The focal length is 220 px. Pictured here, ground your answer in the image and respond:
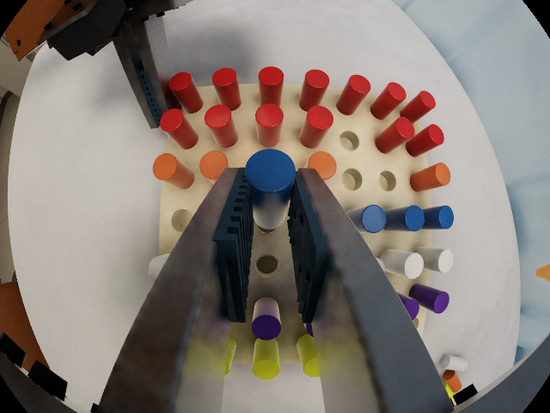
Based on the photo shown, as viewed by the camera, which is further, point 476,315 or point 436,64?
point 436,64

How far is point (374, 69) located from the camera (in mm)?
161

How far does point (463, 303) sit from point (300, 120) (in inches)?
8.68

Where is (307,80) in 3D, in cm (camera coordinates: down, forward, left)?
(-7.0, 10.9, -1.8)

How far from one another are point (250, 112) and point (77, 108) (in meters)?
0.192

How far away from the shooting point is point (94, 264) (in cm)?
13.6

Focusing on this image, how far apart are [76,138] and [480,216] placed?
402 millimetres

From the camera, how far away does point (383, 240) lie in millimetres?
130

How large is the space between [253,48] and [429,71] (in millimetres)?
184

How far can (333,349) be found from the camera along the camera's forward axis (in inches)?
1.11

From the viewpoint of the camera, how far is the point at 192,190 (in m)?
0.129

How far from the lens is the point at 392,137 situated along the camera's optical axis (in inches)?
4.54

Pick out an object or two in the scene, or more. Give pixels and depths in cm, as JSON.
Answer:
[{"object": "purple peg", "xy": [261, 326], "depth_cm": 9.5}, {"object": "blue peg", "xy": [269, 186], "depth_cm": 5.9}, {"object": "loose white peg", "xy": [445, 363], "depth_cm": 12.7}, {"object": "red peg", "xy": [357, 82], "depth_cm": 11.0}, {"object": "yellow peg", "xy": [260, 366], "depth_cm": 9.3}]

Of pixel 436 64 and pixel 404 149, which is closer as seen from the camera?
pixel 404 149

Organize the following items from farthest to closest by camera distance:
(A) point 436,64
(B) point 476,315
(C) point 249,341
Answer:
(A) point 436,64, (B) point 476,315, (C) point 249,341

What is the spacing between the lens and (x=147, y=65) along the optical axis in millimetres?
85

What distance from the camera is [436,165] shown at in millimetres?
107

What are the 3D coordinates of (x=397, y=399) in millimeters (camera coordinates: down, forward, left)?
(18, 13, -11)
